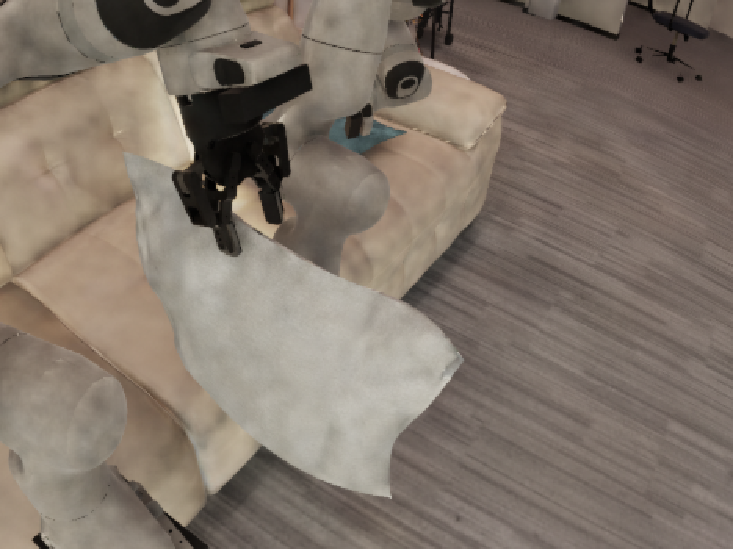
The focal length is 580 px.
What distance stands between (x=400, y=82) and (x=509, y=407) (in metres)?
0.899

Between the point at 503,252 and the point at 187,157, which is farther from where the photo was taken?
the point at 503,252

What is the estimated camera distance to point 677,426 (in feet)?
4.942

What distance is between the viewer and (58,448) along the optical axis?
43.5 cm

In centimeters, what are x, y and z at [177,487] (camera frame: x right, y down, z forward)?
(-35.0, 39.1, 98.7)

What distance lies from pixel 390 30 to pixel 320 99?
47.8 centimetres

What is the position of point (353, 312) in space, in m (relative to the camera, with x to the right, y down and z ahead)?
(-0.013, 0.036, 0.557)

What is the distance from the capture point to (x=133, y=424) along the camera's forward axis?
92.2 cm

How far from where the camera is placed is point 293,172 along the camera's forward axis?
0.778 meters

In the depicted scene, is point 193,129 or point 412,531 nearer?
point 193,129

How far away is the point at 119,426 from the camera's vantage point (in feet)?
1.576

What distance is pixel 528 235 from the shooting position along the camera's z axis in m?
2.133

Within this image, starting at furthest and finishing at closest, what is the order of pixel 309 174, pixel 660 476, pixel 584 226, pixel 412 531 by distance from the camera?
1. pixel 584 226
2. pixel 660 476
3. pixel 412 531
4. pixel 309 174

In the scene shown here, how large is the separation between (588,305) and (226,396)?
4.902 feet

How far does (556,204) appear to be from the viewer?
2.335 metres

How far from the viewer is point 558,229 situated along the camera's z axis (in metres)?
2.193

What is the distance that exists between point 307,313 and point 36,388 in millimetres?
265
